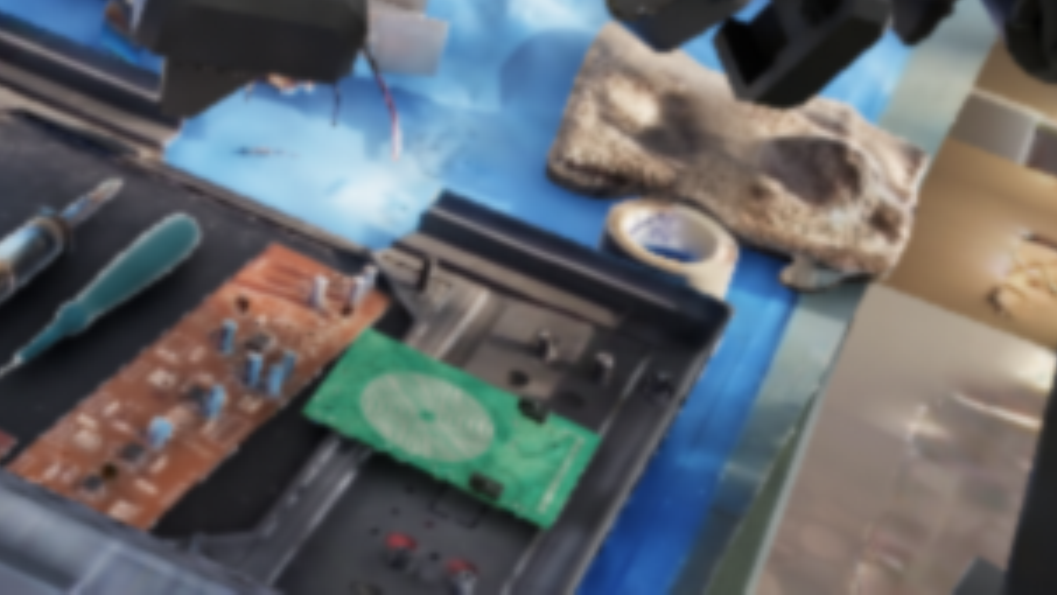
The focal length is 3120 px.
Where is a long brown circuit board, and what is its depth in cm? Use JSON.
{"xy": [267, 351], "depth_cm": 113.4}
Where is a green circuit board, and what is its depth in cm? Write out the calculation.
Pixel: (491, 435)
Opposite edges: (336, 367), (576, 482)
Size in the image = √((576 - 336)² + (482 - 367)²) = 266 px
Real size ≈ 9.5 cm
Depth = focal length · real size / size in the image = 3120 · 9.5 / 266 = 111.4 cm
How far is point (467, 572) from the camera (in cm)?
104.4
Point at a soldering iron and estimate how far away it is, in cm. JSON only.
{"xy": [57, 236], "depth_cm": 114.4}
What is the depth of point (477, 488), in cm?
108.3
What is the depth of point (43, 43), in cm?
127.4
